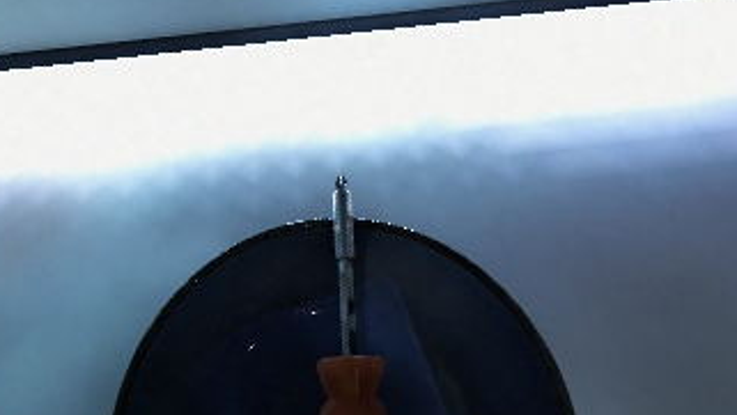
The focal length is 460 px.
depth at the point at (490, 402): 212 millimetres.
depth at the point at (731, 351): 264 millimetres.
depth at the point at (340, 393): 186 millimetres.
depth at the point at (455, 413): 221 millimetres.
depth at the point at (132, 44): 343 millimetres.
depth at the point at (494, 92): 400 millimetres.
